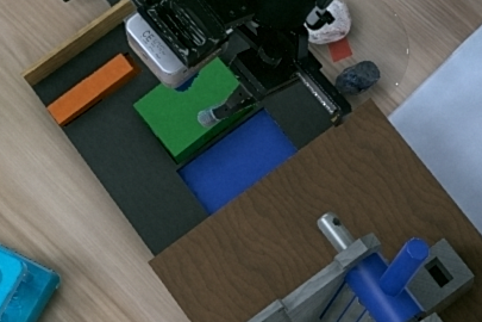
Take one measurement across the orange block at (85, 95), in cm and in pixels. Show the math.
Real size ~ 6.6 cm
Opposite edges: (54, 118), (129, 63)
Apparent size = sqrt((129 - 54)**2 + (118 - 63)**2) = 93 px
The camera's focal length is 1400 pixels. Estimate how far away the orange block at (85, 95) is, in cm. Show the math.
Distance from the camera = focal length * real size / apparent size = 1400 * 6.6 / 93 = 99.4 cm
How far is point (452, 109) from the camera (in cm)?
99.3
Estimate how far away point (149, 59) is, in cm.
76.0
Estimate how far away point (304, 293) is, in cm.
78.8
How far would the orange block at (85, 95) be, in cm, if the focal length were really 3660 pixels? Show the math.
Distance from the camera = focal length * real size / apparent size = 3660 * 6.6 / 93 = 259.7 cm
